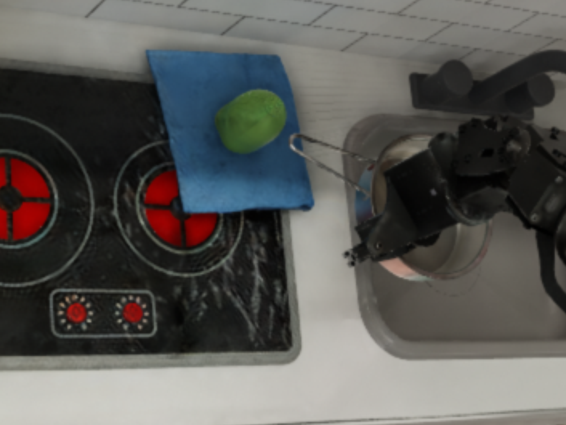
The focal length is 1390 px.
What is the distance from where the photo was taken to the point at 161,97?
36.18 inches

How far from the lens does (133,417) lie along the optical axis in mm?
862

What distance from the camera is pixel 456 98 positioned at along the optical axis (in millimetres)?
1049

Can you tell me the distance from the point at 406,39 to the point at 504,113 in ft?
0.386

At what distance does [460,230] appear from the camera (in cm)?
93.2

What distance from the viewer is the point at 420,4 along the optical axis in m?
0.939

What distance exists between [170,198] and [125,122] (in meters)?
0.056

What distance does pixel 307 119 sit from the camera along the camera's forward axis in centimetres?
98.4

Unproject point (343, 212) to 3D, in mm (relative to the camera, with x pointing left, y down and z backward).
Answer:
(-43, 0, -979)

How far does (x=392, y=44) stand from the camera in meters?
1.008

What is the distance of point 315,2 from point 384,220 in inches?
7.36

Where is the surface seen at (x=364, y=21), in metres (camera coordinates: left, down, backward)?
(-0.057, -0.132, -0.962)

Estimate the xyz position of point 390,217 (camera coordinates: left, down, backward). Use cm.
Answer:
(-6.3, 0.3, -81.2)

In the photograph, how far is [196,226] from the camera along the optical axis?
91.3 cm

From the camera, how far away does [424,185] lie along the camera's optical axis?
79.9 cm

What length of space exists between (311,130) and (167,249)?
5.90 inches

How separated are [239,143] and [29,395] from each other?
21.1 cm
